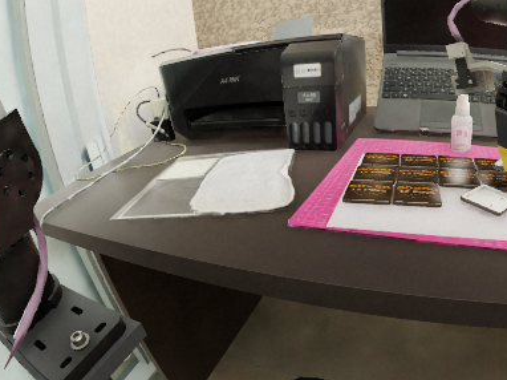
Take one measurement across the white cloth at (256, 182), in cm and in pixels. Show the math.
Physical span ≈ 12.2 cm
Edges: (197, 188), (290, 179)
Span in the image = sqrt((290 - 197)^2 + (188 - 179)^2) = 93 px
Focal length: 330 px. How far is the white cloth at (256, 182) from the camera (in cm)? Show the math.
Distance = focal length * physical span / span in the image = 330 * 12.2 / 93 = 43.3 cm
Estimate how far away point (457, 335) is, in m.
1.008
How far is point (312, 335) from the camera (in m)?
1.105
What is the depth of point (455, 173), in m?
0.361
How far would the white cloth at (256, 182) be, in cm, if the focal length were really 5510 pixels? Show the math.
Distance = focal length * physical span / span in the image = 5510 * 12.2 / 93 = 722.8 cm
